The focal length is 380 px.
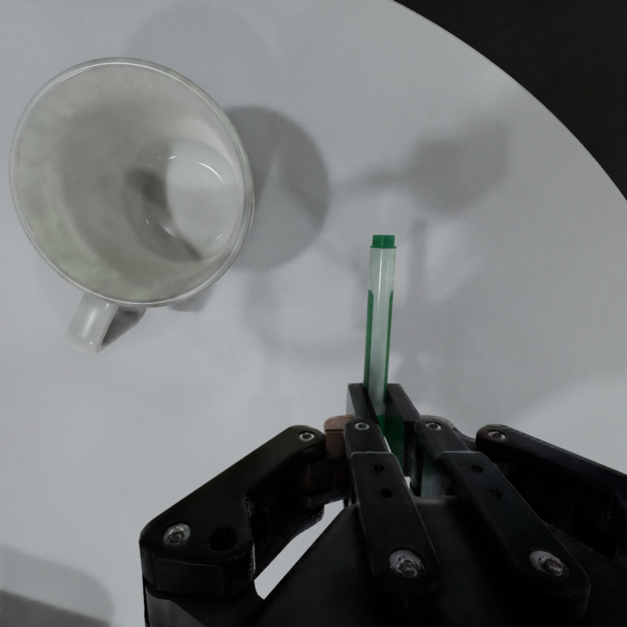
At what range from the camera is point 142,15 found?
213 millimetres

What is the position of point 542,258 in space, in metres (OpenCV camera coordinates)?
(0.153, -0.037, 0.253)

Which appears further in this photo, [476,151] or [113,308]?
[476,151]

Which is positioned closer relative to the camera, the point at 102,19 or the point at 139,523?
the point at 102,19

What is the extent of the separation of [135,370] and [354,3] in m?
0.26

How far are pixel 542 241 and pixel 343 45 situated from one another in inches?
6.88

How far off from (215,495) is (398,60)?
0.803 feet

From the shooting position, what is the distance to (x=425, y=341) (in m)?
0.26

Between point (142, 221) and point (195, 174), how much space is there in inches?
1.67

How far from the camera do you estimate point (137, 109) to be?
0.551 ft

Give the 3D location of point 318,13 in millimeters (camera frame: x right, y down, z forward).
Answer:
(3, -171, 216)

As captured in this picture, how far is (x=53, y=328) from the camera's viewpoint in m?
0.25

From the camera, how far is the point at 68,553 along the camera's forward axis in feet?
0.95

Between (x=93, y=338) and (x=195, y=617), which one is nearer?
(x=195, y=617)

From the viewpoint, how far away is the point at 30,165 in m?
0.15

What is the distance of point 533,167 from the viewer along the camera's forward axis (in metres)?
0.24

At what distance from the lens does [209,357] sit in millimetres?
259

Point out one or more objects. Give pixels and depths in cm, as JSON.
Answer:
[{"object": "white cup", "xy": [99, 212], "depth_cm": 19.2}]
